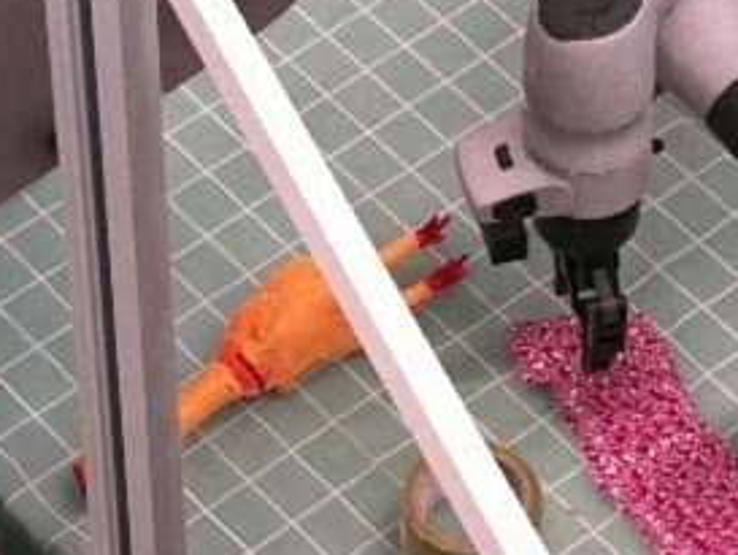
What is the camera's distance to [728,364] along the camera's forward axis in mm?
3381

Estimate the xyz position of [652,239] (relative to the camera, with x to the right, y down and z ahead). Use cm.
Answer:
(20.8, -2.8, 345.2)

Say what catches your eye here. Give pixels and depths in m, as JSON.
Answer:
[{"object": "pink overlapping cards", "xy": [655, 420], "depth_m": 3.346}]

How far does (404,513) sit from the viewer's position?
3241mm

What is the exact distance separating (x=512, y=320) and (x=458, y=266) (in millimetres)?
55

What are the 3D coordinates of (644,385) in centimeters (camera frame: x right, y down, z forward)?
(19.7, 7.7, 336.1)

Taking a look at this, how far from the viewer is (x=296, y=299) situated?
3335 mm

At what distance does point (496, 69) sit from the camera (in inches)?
139.90

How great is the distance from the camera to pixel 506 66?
3555 mm

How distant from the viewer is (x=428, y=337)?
339.6 cm

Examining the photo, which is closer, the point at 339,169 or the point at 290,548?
the point at 290,548

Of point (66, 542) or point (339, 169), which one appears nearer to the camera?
point (66, 542)

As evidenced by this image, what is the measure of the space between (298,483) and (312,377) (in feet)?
0.303

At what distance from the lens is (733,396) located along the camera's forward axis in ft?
11.035

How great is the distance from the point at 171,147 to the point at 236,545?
1.193ft

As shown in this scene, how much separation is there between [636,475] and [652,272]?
0.186 m

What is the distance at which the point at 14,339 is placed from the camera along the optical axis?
3392mm
